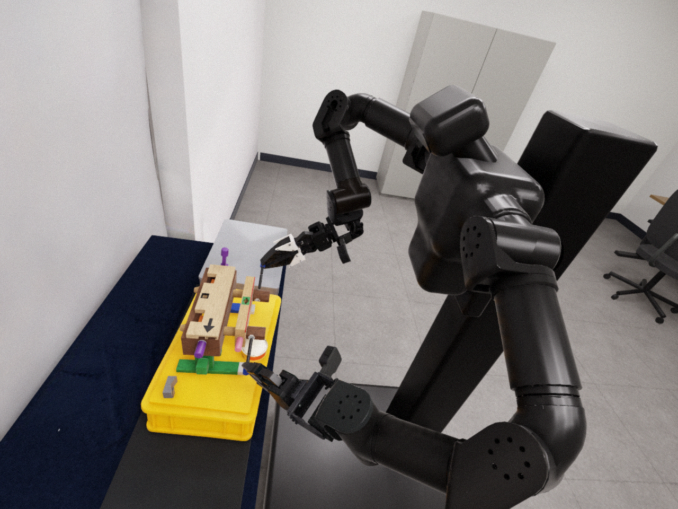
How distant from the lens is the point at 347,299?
2.513 meters

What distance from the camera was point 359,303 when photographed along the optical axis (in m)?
2.507

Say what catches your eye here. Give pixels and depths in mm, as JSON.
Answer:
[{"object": "wooden board", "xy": [214, 304], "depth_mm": 888}]

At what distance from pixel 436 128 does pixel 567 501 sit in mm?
2035

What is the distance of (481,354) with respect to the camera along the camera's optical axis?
3.225 ft

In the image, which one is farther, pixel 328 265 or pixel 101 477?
pixel 328 265

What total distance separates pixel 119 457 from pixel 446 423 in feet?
3.308

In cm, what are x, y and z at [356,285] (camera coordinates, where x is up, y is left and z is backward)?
(-24.2, -13.9, -266.1)

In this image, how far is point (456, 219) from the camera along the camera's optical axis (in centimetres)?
65.1

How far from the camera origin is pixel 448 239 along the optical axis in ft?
2.228

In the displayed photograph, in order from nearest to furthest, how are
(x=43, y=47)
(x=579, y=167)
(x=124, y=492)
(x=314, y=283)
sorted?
1. (x=579, y=167)
2. (x=124, y=492)
3. (x=43, y=47)
4. (x=314, y=283)

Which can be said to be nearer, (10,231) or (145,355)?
(10,231)

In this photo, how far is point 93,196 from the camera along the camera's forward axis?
1.133 metres

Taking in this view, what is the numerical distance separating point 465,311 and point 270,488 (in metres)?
1.004

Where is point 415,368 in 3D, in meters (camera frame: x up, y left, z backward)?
(-0.398, -0.266, -1.194)

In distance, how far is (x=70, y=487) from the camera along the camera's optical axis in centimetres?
75.9

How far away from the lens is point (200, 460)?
2.779 ft

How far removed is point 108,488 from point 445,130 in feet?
3.428
